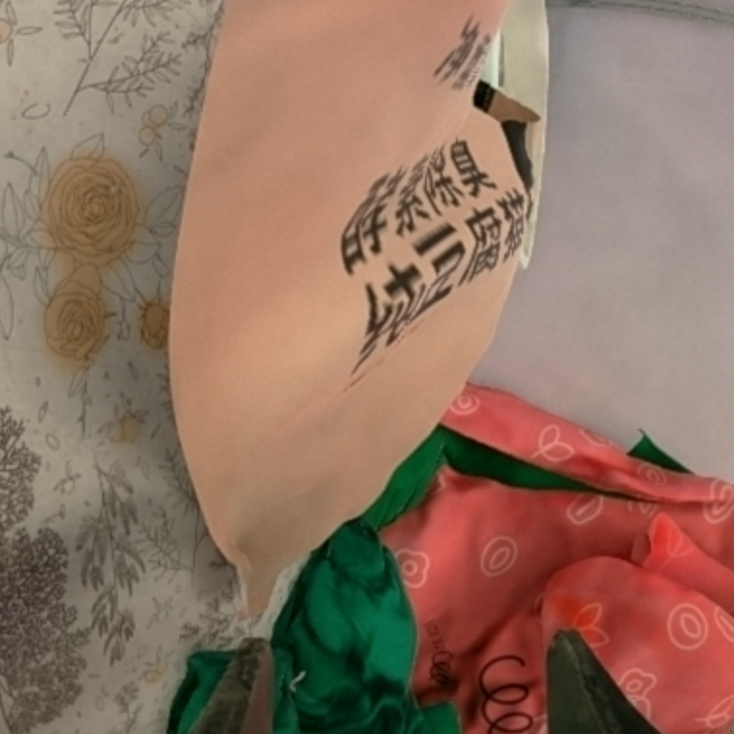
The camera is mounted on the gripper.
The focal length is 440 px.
The scene depth at pixel column 447, row 651 is 0.410 meters.
Measured from the camera, the closer of pixel column 145, row 422 and pixel column 31, row 510 is pixel column 31, row 510.
In camera coordinates, pixel column 487, row 74 has a depth of 0.234 meters.
Measured from the camera, the closer of pixel column 294, row 242 and pixel column 124, row 10 is pixel column 294, row 242.
Pixel column 667, row 447 is at a depth of 0.462 meters.
A string stretched from pixel column 124, row 10 to pixel column 487, row 74 would measure 0.215 meters.
Measured in 3D, the distance from pixel column 294, row 242 to pixel column 145, row 422 is 0.148 meters.
